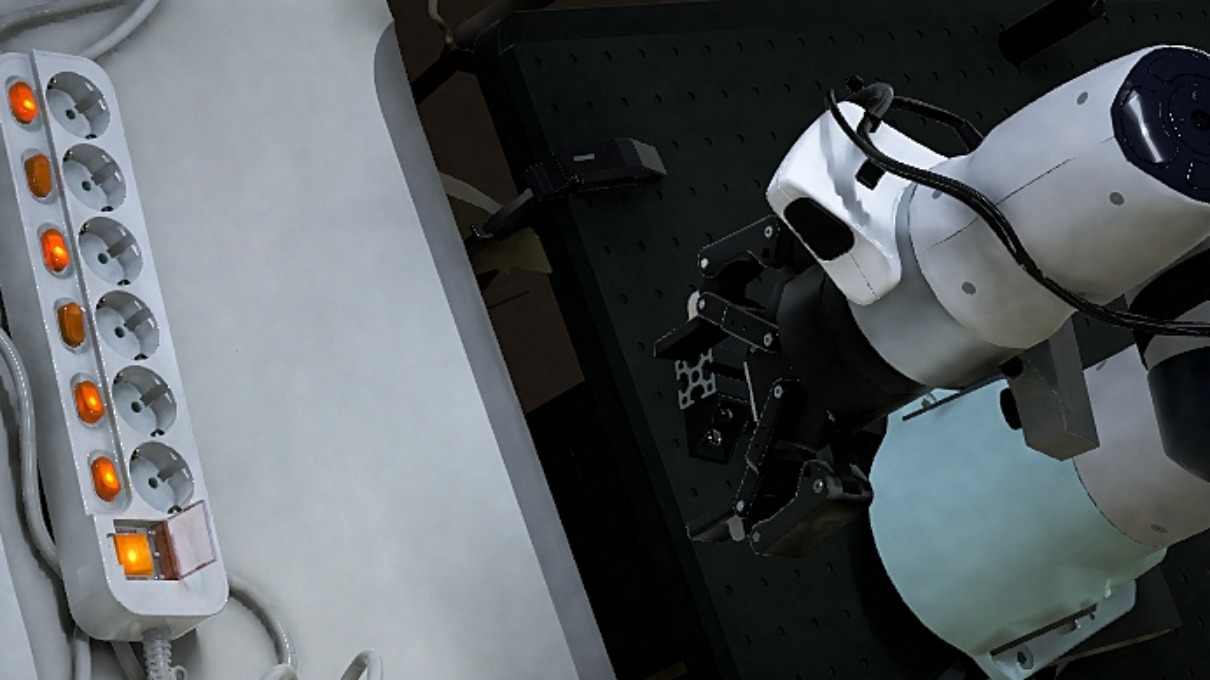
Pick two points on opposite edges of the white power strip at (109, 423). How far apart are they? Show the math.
Real size ≈ 32.4 cm
Endpoints: (27, 52), (161, 653)
Apparent size = √((161 - 27)² + (653 - 52)²) = 616 px
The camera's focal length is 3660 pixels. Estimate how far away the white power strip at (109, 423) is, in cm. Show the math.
Depth = focal length × real size / apparent size = 3660 × 32.4 / 616 = 192.5 cm
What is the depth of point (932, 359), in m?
1.553
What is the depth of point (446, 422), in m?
2.034
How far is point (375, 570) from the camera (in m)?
1.959
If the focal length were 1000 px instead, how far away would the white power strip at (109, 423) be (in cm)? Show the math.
Depth = focal length × real size / apparent size = 1000 × 32.4 / 616 = 52.6 cm
